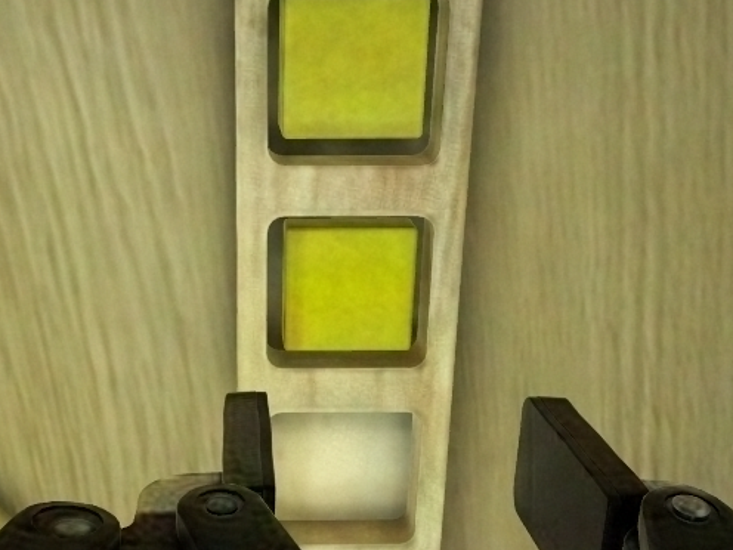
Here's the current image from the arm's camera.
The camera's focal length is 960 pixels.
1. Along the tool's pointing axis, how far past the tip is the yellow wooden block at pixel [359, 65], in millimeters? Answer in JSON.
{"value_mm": 59}
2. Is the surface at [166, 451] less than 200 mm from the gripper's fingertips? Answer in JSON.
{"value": true}
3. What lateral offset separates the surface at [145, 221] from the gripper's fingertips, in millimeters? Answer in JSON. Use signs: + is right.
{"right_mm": -48}
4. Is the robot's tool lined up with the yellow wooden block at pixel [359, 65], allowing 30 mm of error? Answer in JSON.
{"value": false}
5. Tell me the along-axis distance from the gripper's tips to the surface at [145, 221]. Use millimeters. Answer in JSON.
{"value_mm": 80}
